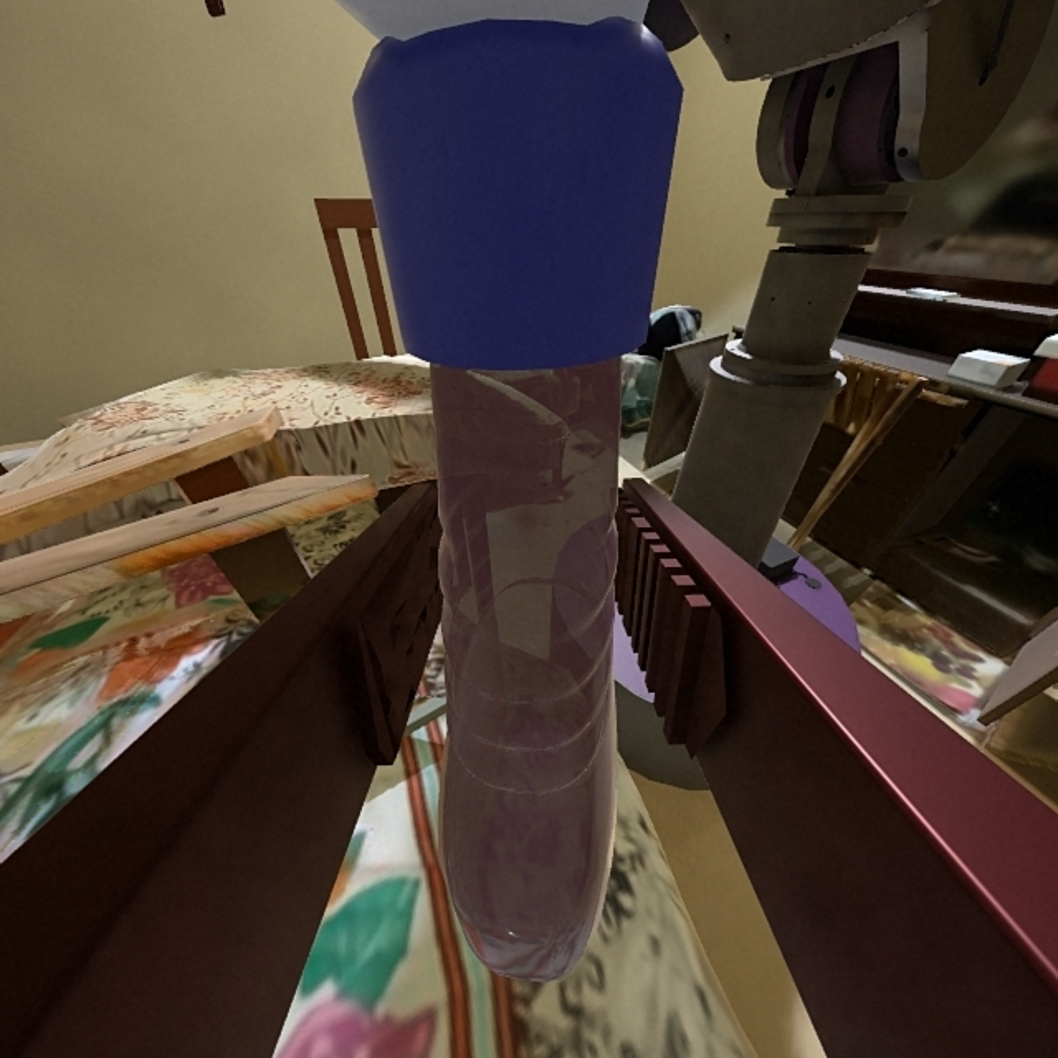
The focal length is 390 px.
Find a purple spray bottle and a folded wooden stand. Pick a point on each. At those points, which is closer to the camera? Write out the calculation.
Purple spray bottle: pixel (505, 739), depth ≈ 6.3 cm
Folded wooden stand: pixel (885, 404), depth ≈ 90.4 cm
Compare the depths: 6.3 < 90.4
Closer: purple spray bottle
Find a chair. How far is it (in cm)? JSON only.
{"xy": [347, 215], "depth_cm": 134.1}
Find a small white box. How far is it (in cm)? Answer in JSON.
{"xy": [967, 371], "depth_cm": 91.9}
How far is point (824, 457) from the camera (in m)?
1.266
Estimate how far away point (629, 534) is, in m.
0.064
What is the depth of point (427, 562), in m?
0.061
